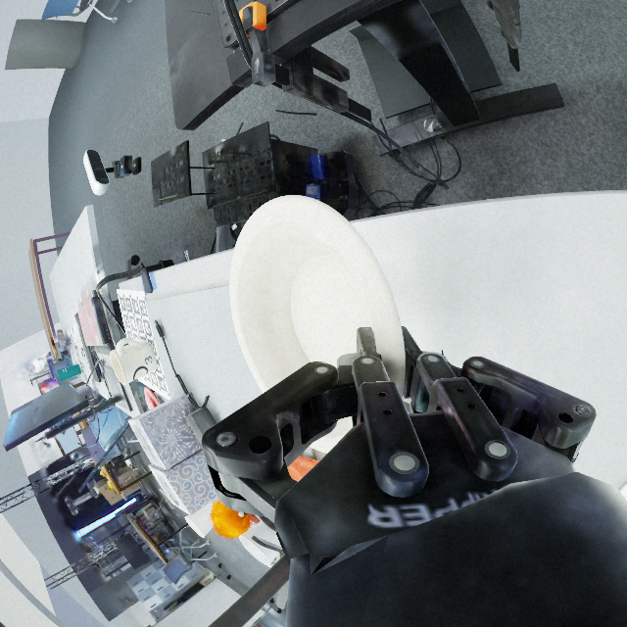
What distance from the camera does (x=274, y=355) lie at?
23.8cm

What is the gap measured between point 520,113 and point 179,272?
3.107ft

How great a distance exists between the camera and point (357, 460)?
75mm

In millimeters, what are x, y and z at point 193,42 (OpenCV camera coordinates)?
(-160, -362, 292)

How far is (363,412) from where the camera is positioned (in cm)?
9.0

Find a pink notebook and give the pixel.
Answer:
(95, 322)

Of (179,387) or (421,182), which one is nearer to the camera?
(179,387)

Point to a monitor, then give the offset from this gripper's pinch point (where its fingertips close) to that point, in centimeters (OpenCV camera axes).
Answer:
[25,425], offset (-93.7, 33.5, 48.9)

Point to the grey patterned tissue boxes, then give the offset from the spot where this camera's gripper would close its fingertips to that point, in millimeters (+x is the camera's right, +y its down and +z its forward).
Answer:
[166,445], offset (-319, 237, 360)

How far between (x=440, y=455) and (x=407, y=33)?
0.516m

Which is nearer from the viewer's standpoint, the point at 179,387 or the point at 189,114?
the point at 189,114

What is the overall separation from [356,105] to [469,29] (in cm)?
69.4

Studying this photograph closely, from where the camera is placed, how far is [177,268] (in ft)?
1.710

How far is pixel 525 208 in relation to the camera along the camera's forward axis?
206 mm

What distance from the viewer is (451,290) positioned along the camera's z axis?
0.869 feet

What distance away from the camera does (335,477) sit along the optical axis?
0.070m

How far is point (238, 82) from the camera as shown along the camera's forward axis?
0.903ft

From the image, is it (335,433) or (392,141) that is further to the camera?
(392,141)

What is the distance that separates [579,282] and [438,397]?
208 millimetres

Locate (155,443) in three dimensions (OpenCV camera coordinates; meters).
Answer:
(-0.299, 0.246, 0.513)

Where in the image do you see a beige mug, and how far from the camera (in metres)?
[133,367], 0.636 metres
